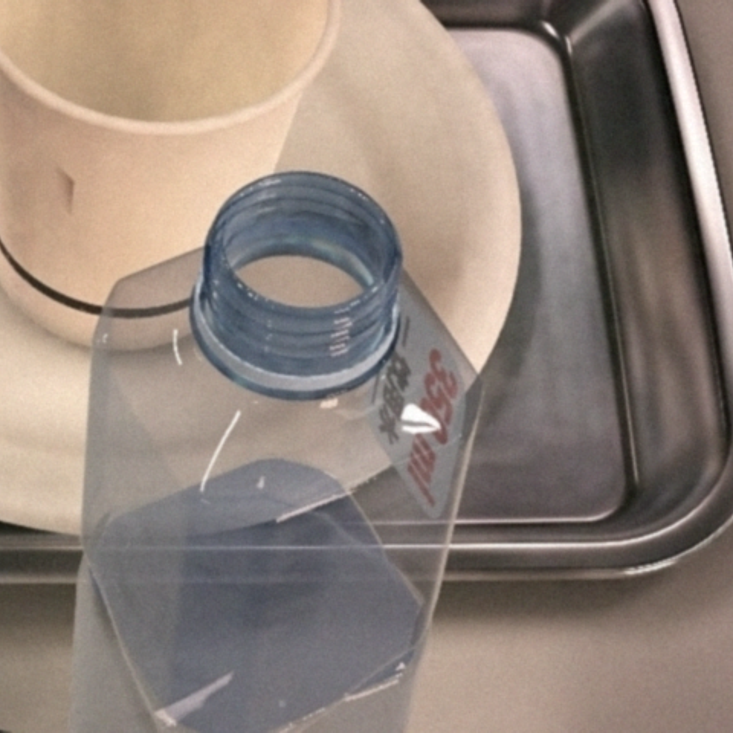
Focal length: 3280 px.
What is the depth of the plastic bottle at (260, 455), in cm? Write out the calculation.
Real size ≈ 6.4 cm
Edge pixels: (85, 445), (467, 468)
Size in the image = √((467 - 85)² + (468 - 445)²) = 383 px
Distance from the camera = focal length · real size / size in the image = 3280 · 6.4 / 383 = 54.8 cm
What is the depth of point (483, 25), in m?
0.766
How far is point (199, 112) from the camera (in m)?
0.706
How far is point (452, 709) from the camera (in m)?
0.656
